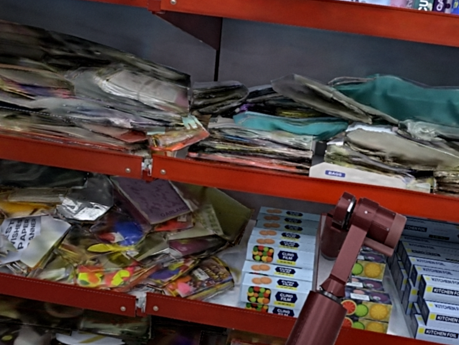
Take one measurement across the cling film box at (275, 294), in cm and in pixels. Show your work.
True size ≈ 6.0 cm
Opposite edges: (274, 305), (278, 277)
Size in pixels = √((278 - 274)² + (305 - 277)²) = 28 px
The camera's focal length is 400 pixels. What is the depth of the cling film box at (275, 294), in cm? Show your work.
Depth = focal length · true size / size in pixels = 400 · 6.0 / 28 = 85.7 cm
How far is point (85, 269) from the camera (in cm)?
92.5
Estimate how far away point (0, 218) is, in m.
1.058
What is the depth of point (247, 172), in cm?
78.4
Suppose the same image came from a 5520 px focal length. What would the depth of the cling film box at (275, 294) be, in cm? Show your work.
Depth = focal length · true size / size in pixels = 5520 · 6.0 / 28 = 1182.9 cm
